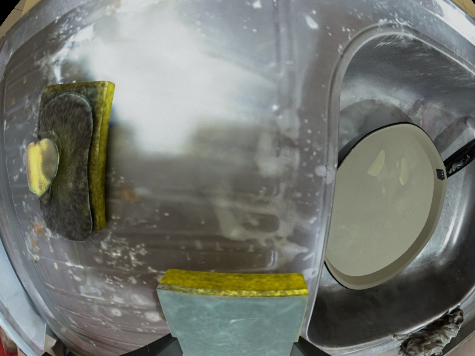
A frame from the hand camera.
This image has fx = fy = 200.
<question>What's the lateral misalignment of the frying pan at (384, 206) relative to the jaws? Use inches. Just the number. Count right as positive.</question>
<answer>7.3</answer>
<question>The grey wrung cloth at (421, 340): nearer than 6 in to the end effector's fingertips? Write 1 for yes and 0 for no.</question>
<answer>0</answer>
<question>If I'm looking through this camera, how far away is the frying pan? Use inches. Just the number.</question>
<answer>8.8</answer>
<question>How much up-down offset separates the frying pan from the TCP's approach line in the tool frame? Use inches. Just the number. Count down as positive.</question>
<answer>-2.7</answer>
